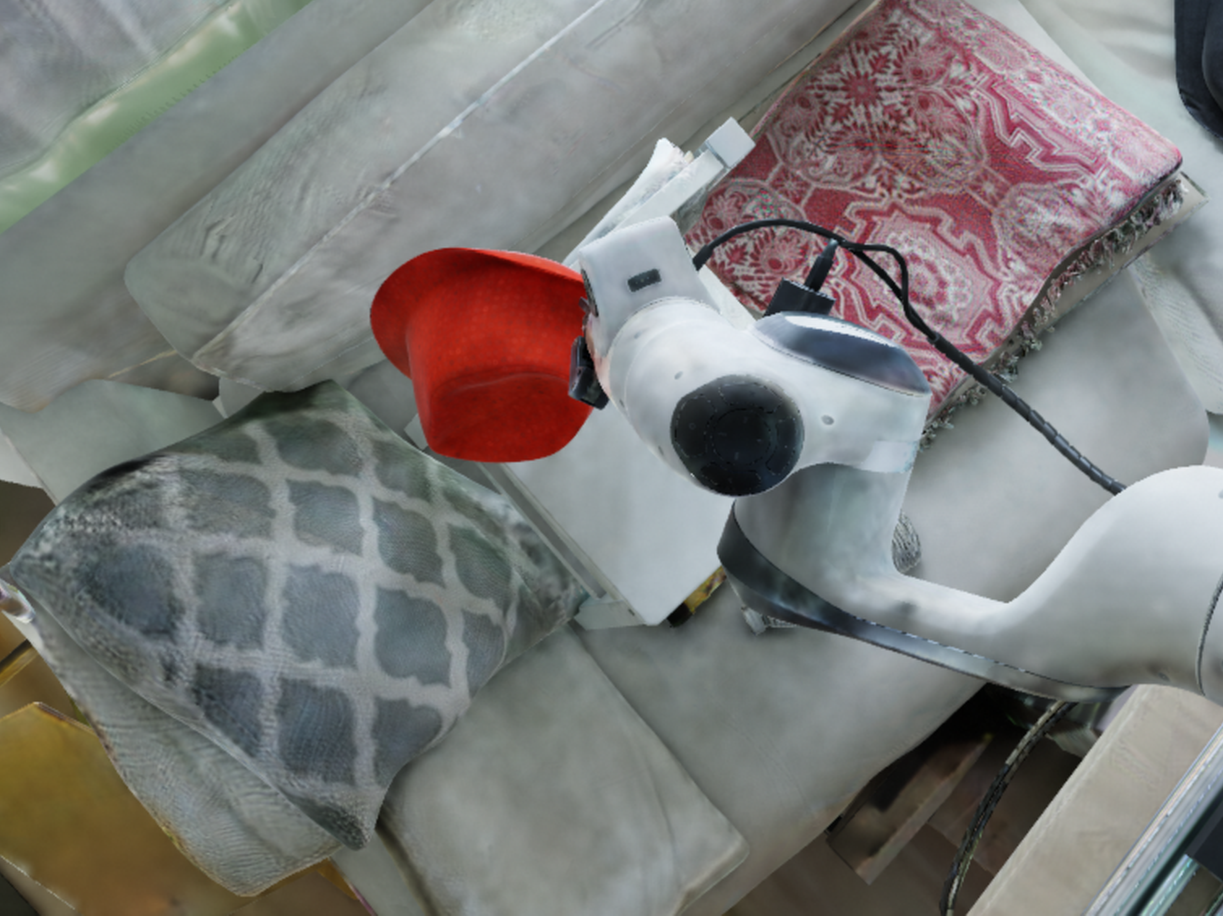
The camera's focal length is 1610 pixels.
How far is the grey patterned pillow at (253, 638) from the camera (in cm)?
155.3
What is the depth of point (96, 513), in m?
1.499
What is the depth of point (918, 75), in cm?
166.5
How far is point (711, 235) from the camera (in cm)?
167.9
